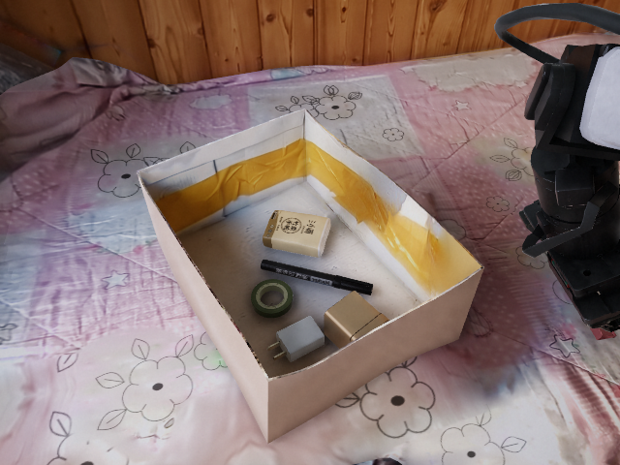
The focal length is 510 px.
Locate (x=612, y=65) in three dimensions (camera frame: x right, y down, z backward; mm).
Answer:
(162, -89, -275)

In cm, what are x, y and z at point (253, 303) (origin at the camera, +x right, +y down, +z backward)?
(-6.4, 8.1, -58.1)

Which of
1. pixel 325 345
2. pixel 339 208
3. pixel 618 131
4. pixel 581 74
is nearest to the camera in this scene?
pixel 618 131

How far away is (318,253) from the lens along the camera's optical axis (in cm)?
62.4

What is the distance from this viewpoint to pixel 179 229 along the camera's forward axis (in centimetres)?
65.9

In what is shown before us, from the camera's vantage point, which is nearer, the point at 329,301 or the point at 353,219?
the point at 329,301

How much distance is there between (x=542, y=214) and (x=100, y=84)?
2.317 feet

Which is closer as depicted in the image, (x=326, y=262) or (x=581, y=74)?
(x=581, y=74)

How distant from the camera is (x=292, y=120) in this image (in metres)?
0.65

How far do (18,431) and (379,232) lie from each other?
42.9cm

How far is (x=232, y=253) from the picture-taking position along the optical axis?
64.6 centimetres

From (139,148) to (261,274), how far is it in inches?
12.35

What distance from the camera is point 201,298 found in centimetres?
50.7

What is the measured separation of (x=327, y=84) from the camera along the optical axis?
0.90 meters

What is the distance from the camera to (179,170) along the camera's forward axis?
1.954ft

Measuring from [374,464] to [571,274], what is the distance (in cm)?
24.0

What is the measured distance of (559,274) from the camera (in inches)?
17.67
